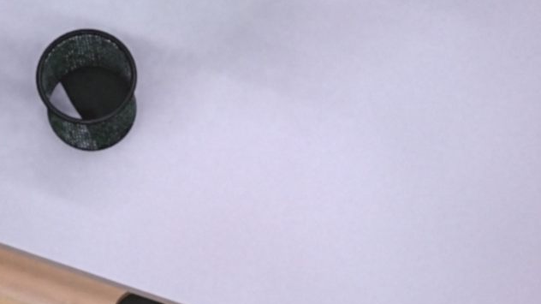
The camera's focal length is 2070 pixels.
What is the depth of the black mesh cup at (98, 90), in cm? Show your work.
Actual size ≈ 8.7 cm
Edges: (37, 90), (135, 90)
Size in the image = 135 − 37 = 98 px
Depth = focal length × actual size ÷ size in the image = 2070 × 8.7 ÷ 98 = 183.8 cm
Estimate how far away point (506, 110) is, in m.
1.95
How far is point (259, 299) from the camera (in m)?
1.89
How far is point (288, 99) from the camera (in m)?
1.95
